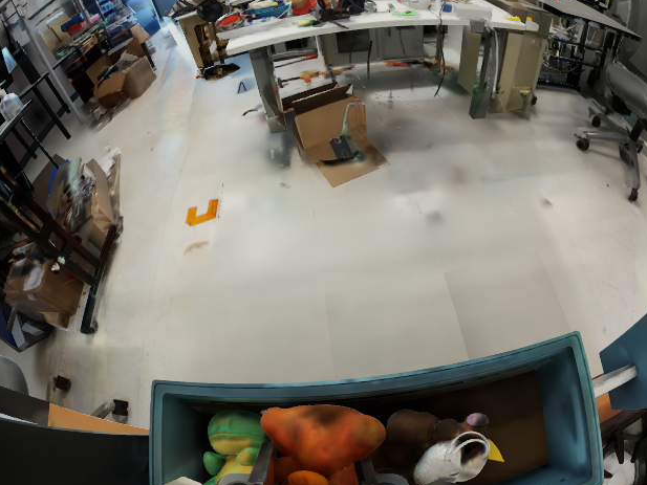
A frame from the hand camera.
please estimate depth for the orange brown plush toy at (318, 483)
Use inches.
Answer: ~3.6in
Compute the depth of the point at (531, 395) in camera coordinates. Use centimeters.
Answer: ~15.7cm
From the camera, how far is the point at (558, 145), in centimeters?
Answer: ~122.9cm
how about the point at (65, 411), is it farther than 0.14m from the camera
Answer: yes
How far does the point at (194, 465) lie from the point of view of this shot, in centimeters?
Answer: ~15.4cm
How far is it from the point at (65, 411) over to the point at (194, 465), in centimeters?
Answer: ~35.1cm
